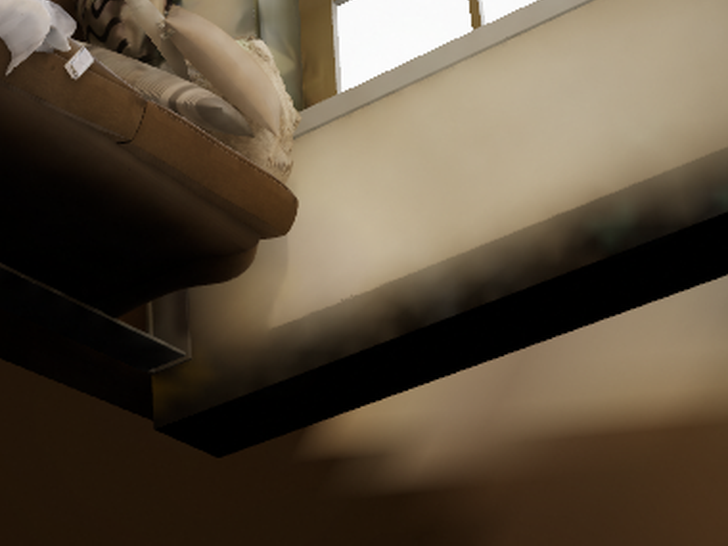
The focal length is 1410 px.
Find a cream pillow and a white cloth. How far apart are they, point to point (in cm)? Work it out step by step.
Cream pillow: at (181, 25), depth ≈ 402.3 cm
White cloth: at (20, 31), depth ≈ 331.4 cm
Offset across the image ≈ 31.5 cm
Depth offset = 402.3 − 331.4 = 70.9 cm
Distance = √(offset across the image² + depth offset²) = √(31.5² + 70.9²) = 77.6 cm
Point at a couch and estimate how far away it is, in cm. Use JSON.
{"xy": [41, 73], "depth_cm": 343.5}
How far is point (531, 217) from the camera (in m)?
4.236
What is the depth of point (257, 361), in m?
4.594
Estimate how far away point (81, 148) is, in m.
3.705
